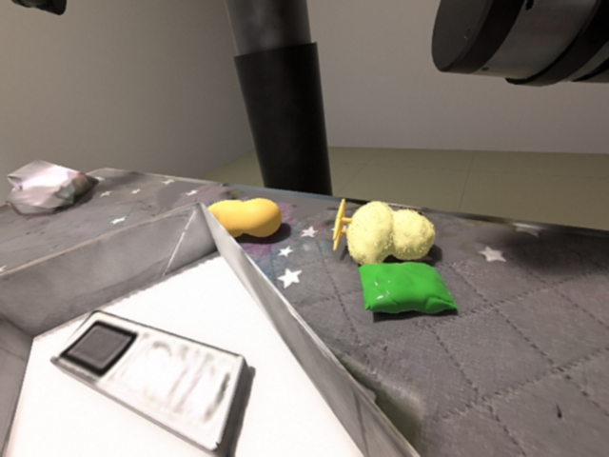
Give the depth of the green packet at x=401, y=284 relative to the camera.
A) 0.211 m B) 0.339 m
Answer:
A
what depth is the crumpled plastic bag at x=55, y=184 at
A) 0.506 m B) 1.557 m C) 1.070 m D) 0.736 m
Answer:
A
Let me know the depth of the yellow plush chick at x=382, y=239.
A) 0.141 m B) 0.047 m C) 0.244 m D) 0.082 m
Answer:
C
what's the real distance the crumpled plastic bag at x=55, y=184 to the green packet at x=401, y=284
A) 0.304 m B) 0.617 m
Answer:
B
